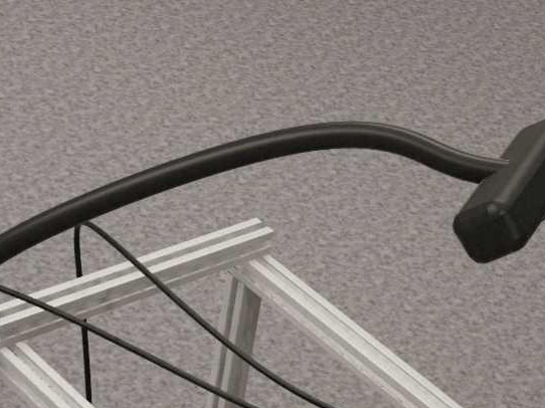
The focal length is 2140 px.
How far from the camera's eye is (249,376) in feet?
7.975

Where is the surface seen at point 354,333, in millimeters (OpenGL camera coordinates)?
(56, -88, -1459)

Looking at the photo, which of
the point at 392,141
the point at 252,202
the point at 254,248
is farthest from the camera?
the point at 252,202

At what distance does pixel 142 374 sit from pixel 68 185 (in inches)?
15.42

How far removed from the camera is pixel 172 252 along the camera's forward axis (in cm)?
146.8

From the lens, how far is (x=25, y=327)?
139.5cm

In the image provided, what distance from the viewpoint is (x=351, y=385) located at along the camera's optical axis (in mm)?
2443

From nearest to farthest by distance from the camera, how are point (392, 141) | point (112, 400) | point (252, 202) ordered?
point (392, 141) < point (112, 400) < point (252, 202)

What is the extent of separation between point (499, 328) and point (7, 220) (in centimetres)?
61.4

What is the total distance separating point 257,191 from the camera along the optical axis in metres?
2.765

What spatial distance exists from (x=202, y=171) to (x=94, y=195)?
5.0 cm

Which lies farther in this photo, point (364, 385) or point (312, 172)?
point (312, 172)

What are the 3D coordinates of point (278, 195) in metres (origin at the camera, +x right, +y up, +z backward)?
(0.007, 0.011, -2.764)

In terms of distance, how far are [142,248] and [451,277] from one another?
1.269 feet

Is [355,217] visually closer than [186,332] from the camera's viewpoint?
No

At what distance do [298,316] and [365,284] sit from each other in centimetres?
113.8

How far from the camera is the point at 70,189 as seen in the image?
2.706m

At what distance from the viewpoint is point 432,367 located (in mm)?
2495

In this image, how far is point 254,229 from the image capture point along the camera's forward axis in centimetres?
151.6

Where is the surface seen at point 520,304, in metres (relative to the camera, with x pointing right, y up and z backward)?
(0.306, -0.125, -2.631)

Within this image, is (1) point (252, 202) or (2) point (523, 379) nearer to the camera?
(2) point (523, 379)

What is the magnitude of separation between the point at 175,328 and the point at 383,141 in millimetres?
1607

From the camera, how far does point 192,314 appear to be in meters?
1.333
